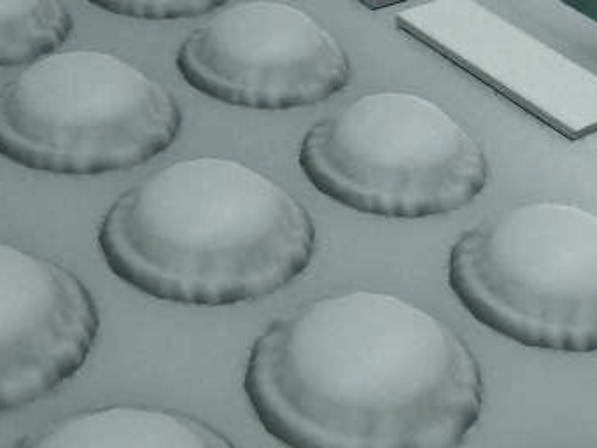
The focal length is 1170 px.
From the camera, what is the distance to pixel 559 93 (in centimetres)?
13.4

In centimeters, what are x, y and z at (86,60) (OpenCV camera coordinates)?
(-2.2, -1.7, 12.4)

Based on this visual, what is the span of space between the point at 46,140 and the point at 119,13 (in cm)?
3.1

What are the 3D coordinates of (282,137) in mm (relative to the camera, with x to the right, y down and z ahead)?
(-2, -9, 126)

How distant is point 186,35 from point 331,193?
35 millimetres

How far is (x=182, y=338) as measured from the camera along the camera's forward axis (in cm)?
10.1

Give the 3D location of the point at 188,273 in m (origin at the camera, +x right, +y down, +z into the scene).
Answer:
(-0.010, 0.004, 0.106)

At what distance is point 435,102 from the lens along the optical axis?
0.440 ft

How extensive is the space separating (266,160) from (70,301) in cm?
2.9

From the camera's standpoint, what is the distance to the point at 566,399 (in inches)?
3.84

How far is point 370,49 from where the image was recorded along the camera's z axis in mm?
143

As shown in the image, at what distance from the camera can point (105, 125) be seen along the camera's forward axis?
0.394 ft

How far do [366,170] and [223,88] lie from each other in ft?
0.074

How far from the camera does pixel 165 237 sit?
0.348 ft

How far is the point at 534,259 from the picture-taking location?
0.104 meters

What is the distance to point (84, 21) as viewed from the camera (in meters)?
0.143
